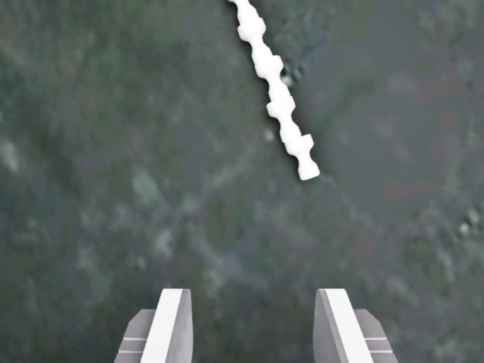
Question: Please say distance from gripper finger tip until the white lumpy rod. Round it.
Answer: About 10 centimetres

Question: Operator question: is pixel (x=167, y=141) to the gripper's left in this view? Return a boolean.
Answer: True

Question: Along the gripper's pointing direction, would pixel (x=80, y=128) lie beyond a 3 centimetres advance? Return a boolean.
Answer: True

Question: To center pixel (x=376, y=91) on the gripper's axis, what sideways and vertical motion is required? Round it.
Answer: 5 centimetres to the right; 5 centimetres up

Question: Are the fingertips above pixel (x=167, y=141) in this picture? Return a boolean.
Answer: False

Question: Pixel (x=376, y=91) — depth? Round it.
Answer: About 17 centimetres

